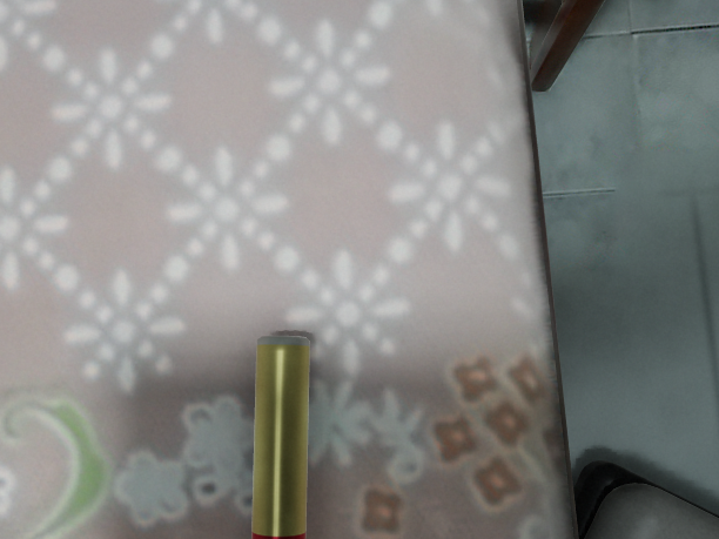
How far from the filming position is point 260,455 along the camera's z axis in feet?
0.434

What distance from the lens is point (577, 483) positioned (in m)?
0.813

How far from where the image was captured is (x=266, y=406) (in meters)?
0.133

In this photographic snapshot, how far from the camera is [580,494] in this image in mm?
788

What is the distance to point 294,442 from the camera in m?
0.132

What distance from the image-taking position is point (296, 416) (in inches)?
5.24

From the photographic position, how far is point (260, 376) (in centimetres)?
13.5
